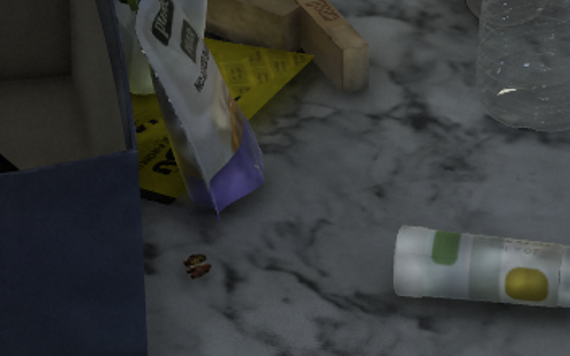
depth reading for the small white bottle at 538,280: 6.2 ft
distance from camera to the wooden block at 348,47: 6.7 ft
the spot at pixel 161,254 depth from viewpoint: 6.4 ft
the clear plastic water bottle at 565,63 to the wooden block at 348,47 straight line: 0.4 ft
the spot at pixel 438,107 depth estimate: 6.7 ft
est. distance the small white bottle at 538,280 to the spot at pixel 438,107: 0.6 ft
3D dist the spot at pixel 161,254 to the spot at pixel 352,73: 0.6 ft
